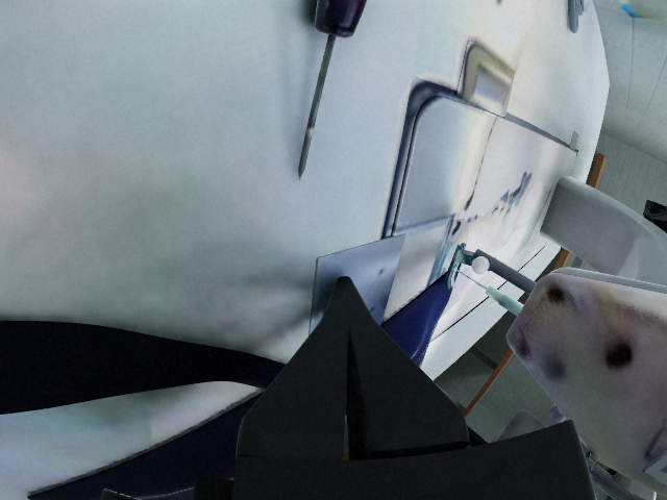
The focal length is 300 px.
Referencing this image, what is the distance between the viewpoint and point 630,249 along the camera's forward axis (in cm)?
22.3

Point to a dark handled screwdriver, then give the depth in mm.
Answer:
(332, 18), 55 mm

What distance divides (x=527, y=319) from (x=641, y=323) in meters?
0.056

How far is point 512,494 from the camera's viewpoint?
3.5 centimetres

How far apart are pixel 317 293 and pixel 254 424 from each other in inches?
2.71

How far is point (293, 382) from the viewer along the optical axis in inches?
2.32

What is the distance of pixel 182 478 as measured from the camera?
0.101 m

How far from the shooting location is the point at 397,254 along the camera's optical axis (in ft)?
0.448

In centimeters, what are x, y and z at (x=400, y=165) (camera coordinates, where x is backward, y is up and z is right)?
(-11.2, 3.3, 2.6)

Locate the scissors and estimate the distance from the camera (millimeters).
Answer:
(573,11), 146 millimeters

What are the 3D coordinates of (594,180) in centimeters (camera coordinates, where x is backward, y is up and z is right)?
(-111.0, 35.5, 133.6)

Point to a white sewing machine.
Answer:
(607,340)

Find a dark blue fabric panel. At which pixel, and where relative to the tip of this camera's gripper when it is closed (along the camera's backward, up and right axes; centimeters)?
(68,356), offset (6.4, -1.5, -7.9)

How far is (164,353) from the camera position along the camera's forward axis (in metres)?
0.079

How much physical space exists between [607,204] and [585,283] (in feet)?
0.992

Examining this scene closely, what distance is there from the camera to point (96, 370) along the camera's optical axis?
0.066 m

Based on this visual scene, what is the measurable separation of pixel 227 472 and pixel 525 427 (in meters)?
0.548

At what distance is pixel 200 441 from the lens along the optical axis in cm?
10.8

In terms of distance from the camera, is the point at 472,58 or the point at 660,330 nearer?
the point at 660,330

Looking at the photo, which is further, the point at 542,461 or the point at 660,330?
the point at 660,330

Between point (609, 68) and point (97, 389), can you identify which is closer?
point (97, 389)
